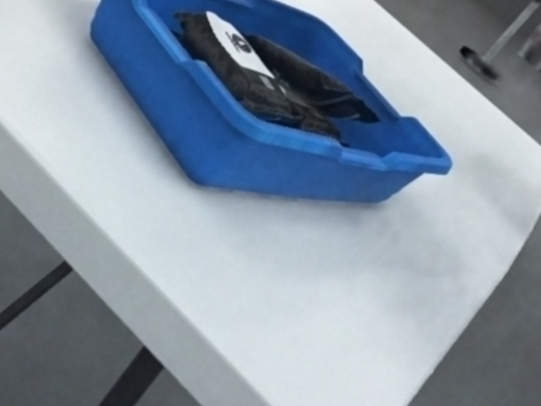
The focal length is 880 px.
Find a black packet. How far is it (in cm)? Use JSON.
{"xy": [209, 33], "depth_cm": 72.7}
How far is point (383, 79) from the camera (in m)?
1.251
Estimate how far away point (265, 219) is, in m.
0.683
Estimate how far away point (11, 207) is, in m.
1.810
